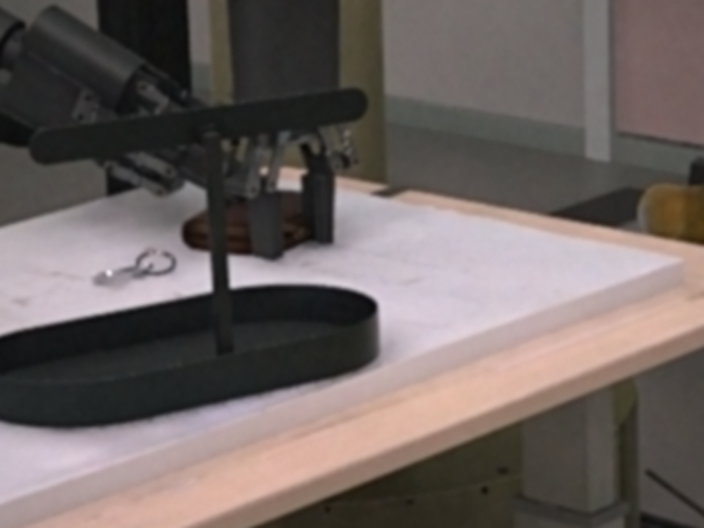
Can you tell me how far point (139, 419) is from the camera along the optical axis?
2250 millimetres

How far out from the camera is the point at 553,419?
2634mm

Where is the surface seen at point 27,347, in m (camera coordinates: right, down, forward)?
(-0.224, 0.057, 2.370)

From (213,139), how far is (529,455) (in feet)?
1.71

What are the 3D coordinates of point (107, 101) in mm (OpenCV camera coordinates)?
(-193, -129, 2707)

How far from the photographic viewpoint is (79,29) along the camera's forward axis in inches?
106.96

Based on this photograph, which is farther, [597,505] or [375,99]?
[375,99]

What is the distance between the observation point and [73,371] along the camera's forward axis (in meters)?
2.36

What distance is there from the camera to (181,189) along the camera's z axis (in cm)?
273.4

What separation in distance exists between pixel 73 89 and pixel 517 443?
604 mm

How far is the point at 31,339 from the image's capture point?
2370 millimetres

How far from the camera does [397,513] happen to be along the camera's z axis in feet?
9.71

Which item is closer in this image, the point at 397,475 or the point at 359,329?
the point at 359,329

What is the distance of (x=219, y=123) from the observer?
7.434 feet

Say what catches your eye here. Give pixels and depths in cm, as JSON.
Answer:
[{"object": "black stand", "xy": [109, 383], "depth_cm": 223.6}]

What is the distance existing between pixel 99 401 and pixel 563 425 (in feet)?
1.67

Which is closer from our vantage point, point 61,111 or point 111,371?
point 111,371

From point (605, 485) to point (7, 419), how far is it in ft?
1.88
